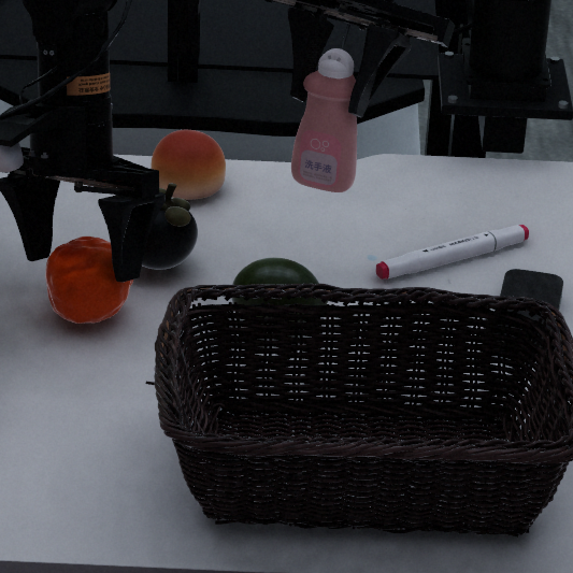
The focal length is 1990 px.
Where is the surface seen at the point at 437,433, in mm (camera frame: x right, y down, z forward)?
(114, 112, 1509)

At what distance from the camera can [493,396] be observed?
1523 mm

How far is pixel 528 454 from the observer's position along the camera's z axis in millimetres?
1344

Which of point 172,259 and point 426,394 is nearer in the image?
point 426,394

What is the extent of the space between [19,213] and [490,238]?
411 millimetres

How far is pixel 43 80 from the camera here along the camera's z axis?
1.58 m

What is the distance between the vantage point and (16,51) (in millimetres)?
2006

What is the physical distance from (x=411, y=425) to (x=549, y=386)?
0.12 metres

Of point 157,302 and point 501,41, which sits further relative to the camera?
point 501,41

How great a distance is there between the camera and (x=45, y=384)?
1.56 m

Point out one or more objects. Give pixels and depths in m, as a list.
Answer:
- dark brown wicker basket [456, 505]: 1.394 m
- orange tangerine [73, 277]: 1.597 m
- pink bottle [327, 156]: 1.640 m
- white marker pen [461, 249]: 1.728 m

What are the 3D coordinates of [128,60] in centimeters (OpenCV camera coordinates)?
(-15.9, -22.7, 199.9)

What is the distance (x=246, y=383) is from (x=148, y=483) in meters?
0.11

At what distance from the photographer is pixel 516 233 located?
1.75 metres

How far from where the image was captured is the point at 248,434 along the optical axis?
149.3 centimetres

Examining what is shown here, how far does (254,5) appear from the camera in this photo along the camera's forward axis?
2119mm

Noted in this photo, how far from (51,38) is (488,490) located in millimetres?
499

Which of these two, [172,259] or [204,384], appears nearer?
[204,384]
